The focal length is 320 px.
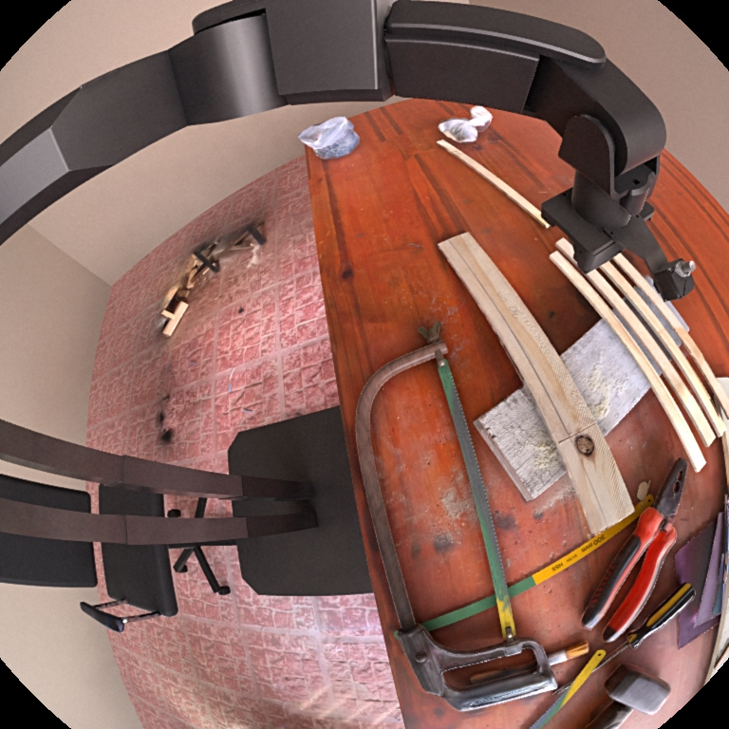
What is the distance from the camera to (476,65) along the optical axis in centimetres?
13.9

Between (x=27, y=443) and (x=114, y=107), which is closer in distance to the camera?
(x=114, y=107)

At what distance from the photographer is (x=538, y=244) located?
38.2 centimetres

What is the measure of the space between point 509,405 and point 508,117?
651 millimetres

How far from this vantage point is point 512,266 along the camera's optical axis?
0.38 m

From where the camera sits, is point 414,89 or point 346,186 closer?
point 414,89

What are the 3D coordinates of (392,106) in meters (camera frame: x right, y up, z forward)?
(0.073, 0.670, 0.650)

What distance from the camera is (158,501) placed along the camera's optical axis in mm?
864

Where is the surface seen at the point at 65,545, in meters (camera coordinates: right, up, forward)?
(-1.156, -0.700, 0.718)

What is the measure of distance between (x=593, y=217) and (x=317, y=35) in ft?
0.81

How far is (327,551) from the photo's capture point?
0.87m

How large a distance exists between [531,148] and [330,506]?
1048mm

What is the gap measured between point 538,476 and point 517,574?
108 millimetres

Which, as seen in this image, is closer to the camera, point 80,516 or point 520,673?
point 520,673

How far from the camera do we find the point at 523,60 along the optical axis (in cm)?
12.0

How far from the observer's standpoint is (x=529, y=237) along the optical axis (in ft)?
1.28

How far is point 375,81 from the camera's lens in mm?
158
